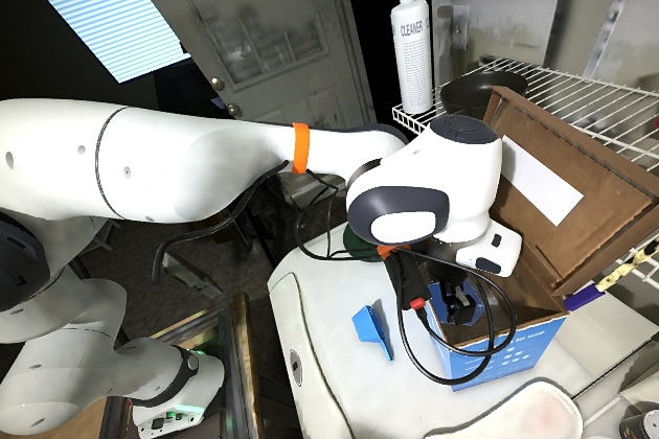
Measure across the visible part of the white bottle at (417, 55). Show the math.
True size ≈ 7.4 cm
Edge pixels: (396, 57), (430, 55)
Apparent size = √((430 - 396)² + (57 - 55)²) = 34 px
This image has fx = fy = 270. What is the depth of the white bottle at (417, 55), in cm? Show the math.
Distance from the camera = focal length · true size / apparent size = 270 · 7.4 / 34 = 58.8 cm
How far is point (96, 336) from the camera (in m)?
0.464
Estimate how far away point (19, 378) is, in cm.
38.5
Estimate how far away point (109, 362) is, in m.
0.469
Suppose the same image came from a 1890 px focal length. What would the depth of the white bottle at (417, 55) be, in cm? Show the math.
Distance from the camera = focal length · true size / apparent size = 1890 · 7.4 / 34 = 411.4 cm
